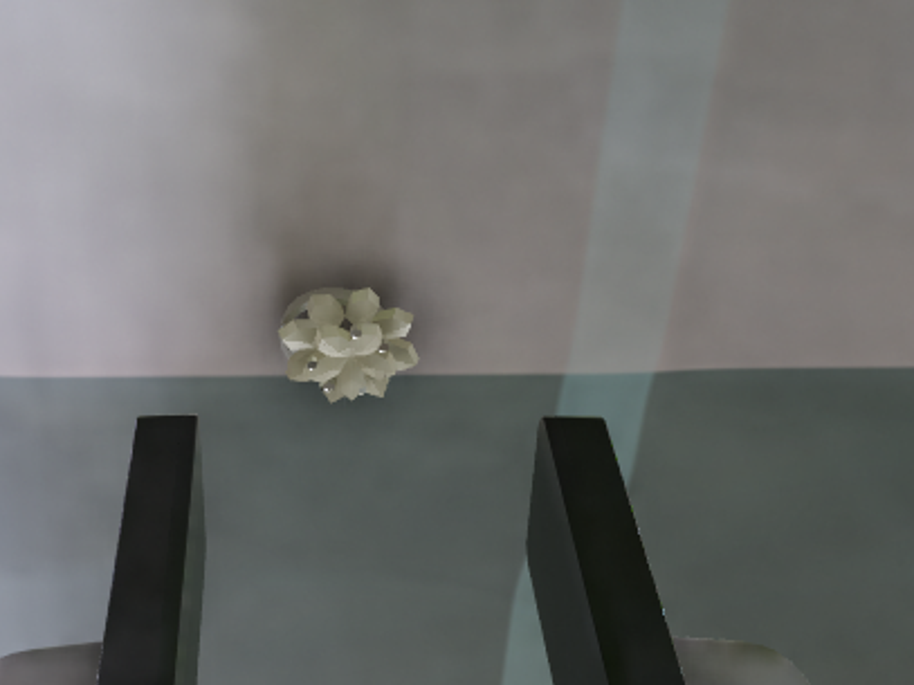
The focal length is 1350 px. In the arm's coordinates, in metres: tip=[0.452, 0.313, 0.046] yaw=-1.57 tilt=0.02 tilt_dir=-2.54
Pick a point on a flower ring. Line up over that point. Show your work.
Flower ring: pixel (351, 371)
Going straight down, the gripper lands at: (347, 224)
Error right in the image ≈ 0.000 m
Error up in the image ≈ -0.020 m
Image right, in the arm's axes = (cos(yaw), sin(yaw)) = (cos(-1.57), sin(-1.57)) = (0.001, -1.000)
Image up, in the arm's axes = (-sin(yaw), cos(yaw)) = (1.000, 0.001)
Move = error right × image right + error up × image up = 0.000 × (0.001, -1.000) + (-0.020) × (1.000, 0.001) = (-0.020, 0.000) m
Goal = tip + move = (0.452, 0.313) + (-0.020, 0.000) = (0.432, 0.313) m
Length of the move = √((-0.020)² + 0.000²) = 0.02000 m
Already lined up (within 0.02 m)? 0.02000 ≥ 0.02, so no
